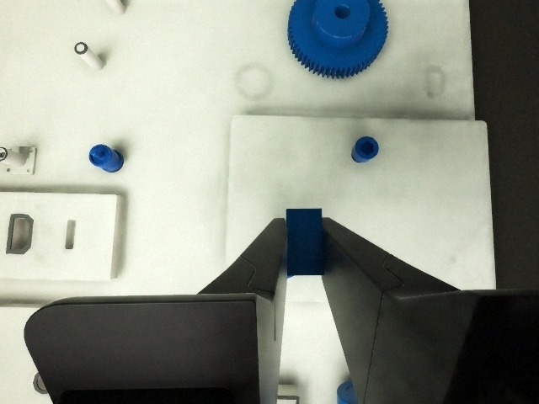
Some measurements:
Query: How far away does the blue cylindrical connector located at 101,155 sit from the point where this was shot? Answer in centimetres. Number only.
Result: 17.9
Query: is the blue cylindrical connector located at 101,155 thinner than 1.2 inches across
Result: yes
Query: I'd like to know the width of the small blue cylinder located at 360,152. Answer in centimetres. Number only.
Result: 1.2
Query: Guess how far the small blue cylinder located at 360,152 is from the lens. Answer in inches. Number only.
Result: 6.6
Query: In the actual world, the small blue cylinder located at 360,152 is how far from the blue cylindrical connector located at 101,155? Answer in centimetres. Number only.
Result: 14.4
